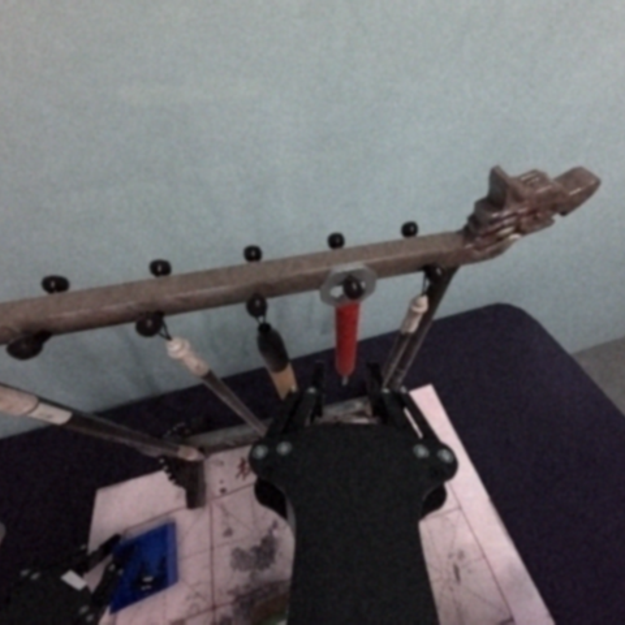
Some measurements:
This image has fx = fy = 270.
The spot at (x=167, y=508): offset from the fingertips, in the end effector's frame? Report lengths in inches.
Left: 8.7in / down: 10.3in / forward: 1.7in
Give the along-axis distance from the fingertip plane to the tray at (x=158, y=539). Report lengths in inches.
0.5in
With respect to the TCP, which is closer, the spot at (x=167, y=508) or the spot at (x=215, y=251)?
The spot at (x=215, y=251)
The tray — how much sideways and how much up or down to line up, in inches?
Left: 8.5in / down: 10.5in
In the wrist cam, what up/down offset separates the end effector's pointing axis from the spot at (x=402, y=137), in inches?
Up: 5.7in
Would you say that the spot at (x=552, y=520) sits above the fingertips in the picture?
No
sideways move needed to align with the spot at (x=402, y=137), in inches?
Right: 1.9in
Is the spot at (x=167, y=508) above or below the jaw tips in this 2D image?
Below
